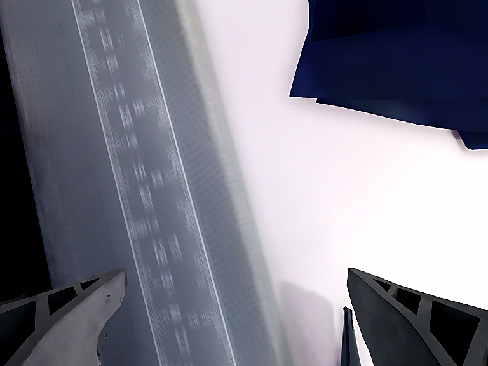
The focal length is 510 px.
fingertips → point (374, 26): 9.8 cm
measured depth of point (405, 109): 17.9 cm
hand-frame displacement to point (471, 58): 8.1 cm to the right, 4.4 cm up and 7.9 cm forward
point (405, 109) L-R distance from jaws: 5.7 cm to the right
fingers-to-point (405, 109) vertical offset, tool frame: 2.7 cm up
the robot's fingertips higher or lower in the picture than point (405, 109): lower
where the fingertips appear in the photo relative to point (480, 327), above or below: above
